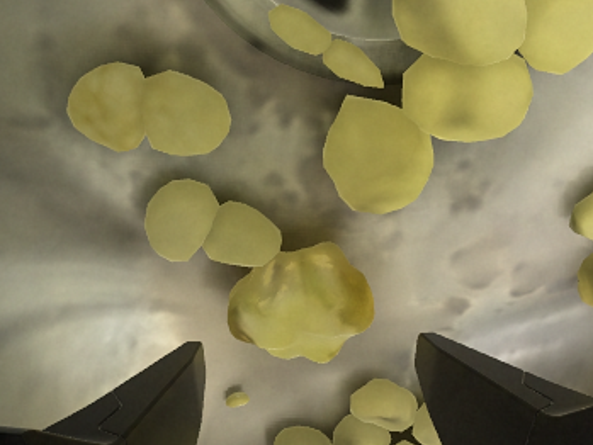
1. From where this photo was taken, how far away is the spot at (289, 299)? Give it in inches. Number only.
4.7
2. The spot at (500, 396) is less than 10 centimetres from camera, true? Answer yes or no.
yes
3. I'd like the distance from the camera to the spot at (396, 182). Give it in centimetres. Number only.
9.9
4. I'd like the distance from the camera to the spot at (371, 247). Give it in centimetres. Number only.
13.8
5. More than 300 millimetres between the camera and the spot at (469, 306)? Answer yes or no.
no
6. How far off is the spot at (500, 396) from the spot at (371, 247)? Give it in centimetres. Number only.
7.3
